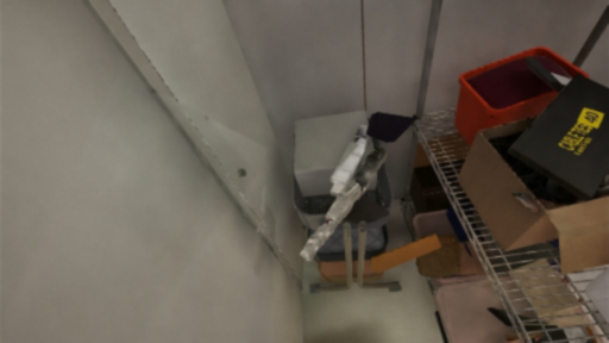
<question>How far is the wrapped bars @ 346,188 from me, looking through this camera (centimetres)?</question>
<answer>75.0 cm or so.</answer>
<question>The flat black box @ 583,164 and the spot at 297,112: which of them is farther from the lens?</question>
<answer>The spot at 297,112 is further away.</answer>
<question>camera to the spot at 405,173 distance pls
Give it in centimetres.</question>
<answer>142.7 cm.</answer>
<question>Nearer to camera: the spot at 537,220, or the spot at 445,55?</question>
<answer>The spot at 537,220 sits closer.</answer>
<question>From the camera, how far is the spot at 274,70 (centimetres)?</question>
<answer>About 94.8 cm.</answer>
